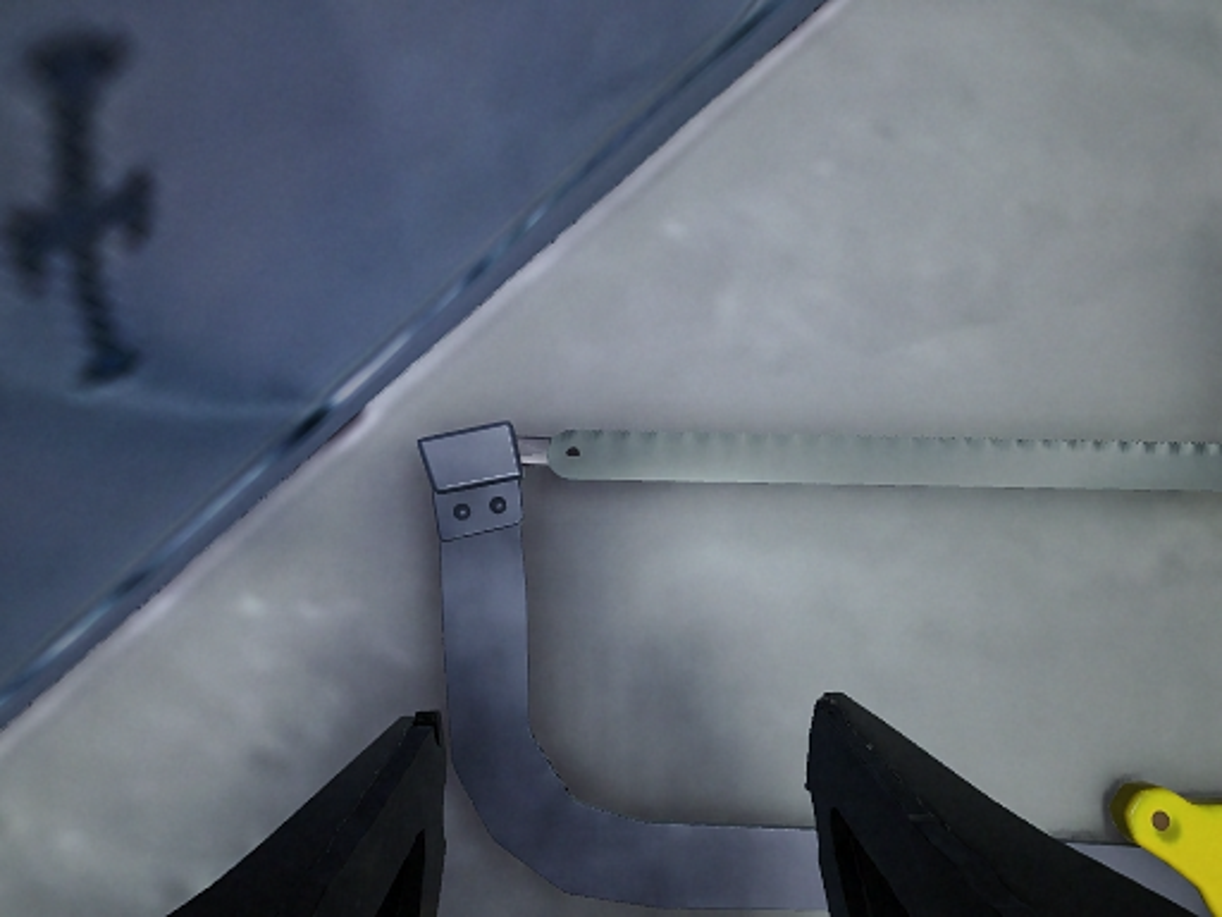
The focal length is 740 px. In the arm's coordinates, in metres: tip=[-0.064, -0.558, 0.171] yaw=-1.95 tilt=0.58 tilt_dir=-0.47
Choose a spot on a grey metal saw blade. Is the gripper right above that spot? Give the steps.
Grey metal saw blade: at (960, 469)
Where the gripper would land: (599, 667)
Error right in the picture ≈ 0.083 m
Error up in the picture ≈ 0.042 m
Picture right, in the arm's axes = (cos(yaw), sin(yaw)) = (cos(-1.95), sin(-1.95)) = (-0.370, -0.929)
Picture up, in the arm's axes = (-sin(yaw), cos(yaw)) = (0.929, -0.370)
Move = error right × picture right + error up × picture up = 0.083 × (-0.370, -0.929) + 0.042 × (0.929, -0.370) = (0.008, -0.093) m
Goal = tip + move = (-0.064, -0.558) + (0.008, -0.093) = (-0.056, -0.651) m
Distance to move = √(0.008² + (-0.093)²) = 0.093 m
Lined up (within 0.02 m)? 0.093 ≥ 0.02, so no
